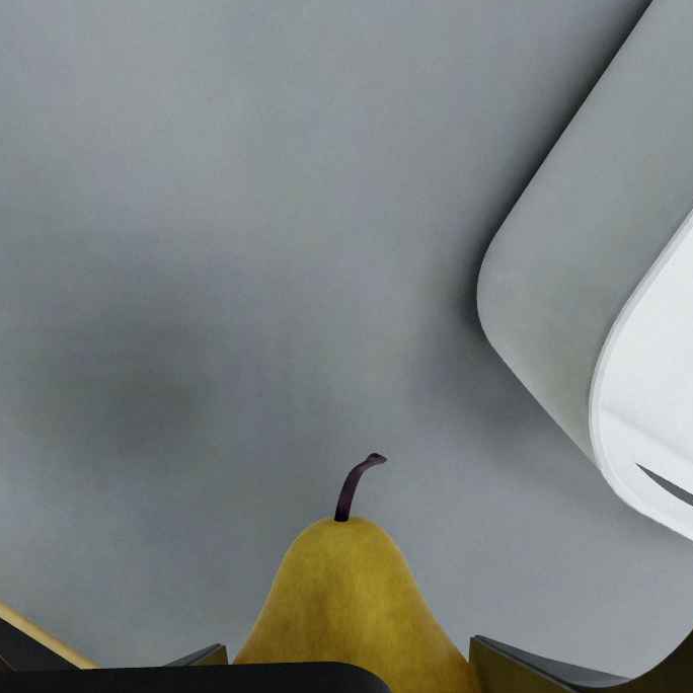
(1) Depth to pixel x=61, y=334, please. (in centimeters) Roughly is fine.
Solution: 19 cm
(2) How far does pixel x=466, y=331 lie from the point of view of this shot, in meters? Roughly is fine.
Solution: 0.22 m
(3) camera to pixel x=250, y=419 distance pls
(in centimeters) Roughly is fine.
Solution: 21 cm
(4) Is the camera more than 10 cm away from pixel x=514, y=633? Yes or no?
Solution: yes
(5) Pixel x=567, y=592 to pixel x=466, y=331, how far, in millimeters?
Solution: 158 mm
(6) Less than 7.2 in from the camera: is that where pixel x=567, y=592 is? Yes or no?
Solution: no
